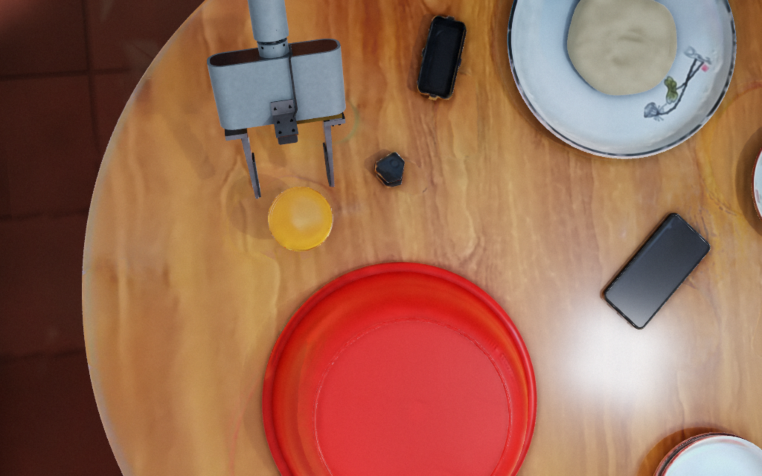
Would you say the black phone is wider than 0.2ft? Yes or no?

yes

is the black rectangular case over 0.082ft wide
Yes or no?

yes

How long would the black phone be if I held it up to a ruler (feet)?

0.6ft

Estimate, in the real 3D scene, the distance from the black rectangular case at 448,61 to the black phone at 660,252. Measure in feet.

1.4ft

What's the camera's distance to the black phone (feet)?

4.2ft

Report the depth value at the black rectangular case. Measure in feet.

4.1ft

